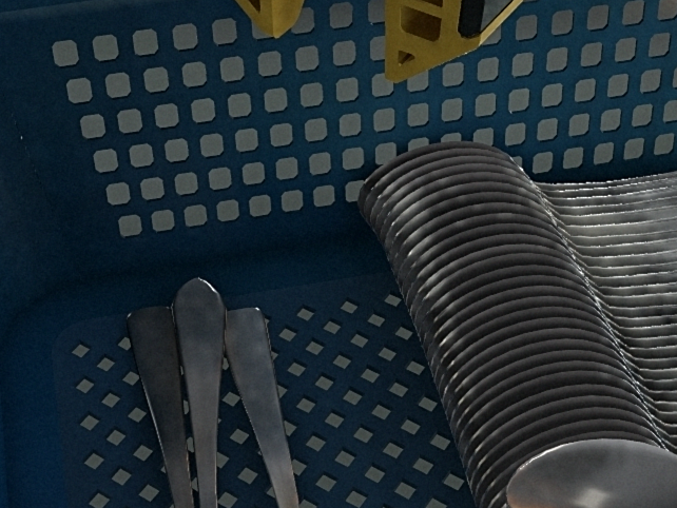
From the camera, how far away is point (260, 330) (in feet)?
1.558

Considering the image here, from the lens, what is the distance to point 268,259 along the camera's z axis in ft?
1.645

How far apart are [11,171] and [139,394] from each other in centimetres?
8.7

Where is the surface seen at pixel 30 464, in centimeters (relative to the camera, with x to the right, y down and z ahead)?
(-10.0, 6.8, 43.7)

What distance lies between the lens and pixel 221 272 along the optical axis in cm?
49.7

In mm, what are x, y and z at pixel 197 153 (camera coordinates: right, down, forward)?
(-49, -35, 474)

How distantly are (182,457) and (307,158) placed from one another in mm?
120

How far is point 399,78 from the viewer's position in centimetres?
35.6

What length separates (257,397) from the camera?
0.451m

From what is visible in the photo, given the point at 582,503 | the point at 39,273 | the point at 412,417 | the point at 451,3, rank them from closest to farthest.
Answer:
the point at 451,3 < the point at 582,503 < the point at 412,417 < the point at 39,273

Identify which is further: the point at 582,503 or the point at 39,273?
the point at 39,273

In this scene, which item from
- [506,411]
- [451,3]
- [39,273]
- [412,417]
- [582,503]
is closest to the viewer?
[451,3]

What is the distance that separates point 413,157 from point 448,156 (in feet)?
0.040

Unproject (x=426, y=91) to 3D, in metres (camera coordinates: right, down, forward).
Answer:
(0.031, -0.057, 0.480)

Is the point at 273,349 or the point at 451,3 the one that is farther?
the point at 273,349

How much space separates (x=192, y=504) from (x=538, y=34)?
0.200 metres

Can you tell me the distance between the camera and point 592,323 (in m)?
0.441

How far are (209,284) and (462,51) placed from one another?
6.86 inches

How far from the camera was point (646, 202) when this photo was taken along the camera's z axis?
1.623 feet

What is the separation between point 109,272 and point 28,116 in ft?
0.231

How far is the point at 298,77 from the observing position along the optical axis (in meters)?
0.465

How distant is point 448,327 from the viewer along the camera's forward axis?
439 mm
